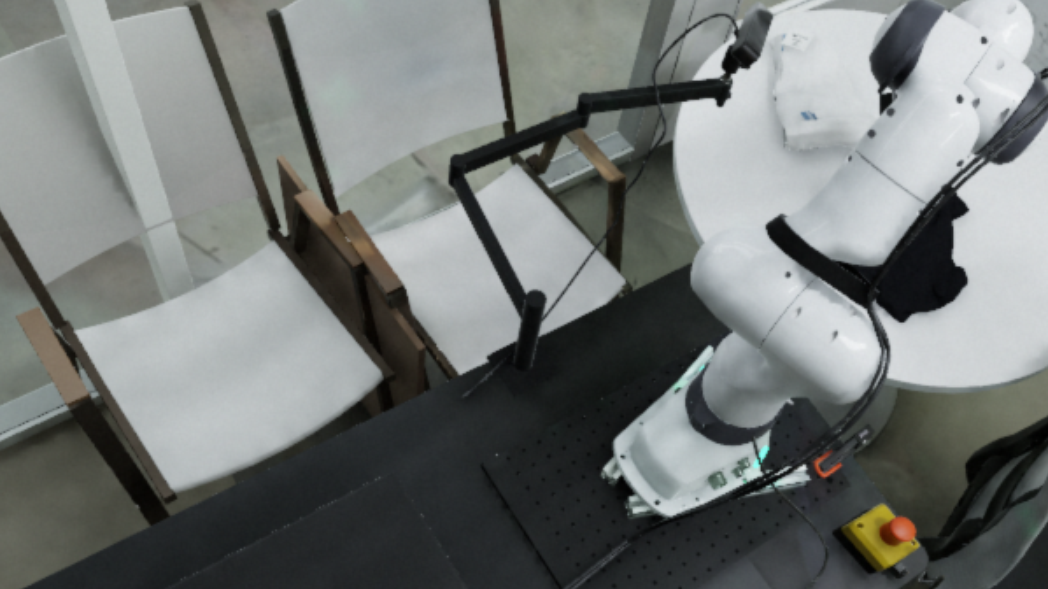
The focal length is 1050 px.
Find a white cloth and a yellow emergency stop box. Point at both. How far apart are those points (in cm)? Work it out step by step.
White cloth: pixel (814, 74), depth: about 202.3 cm
Yellow emergency stop box: pixel (866, 525), depth: about 147.3 cm
Gap in the image plane: about 79.0 cm
Depth gap = 202.3 - 147.3 = 55.0 cm
Total distance = sqrt(gap in the image plane^2 + depth gap^2) = sqrt(79.0^2 + 55.0^2) = 96.3 cm
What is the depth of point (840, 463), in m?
1.556
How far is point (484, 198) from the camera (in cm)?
217.1
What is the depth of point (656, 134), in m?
2.808
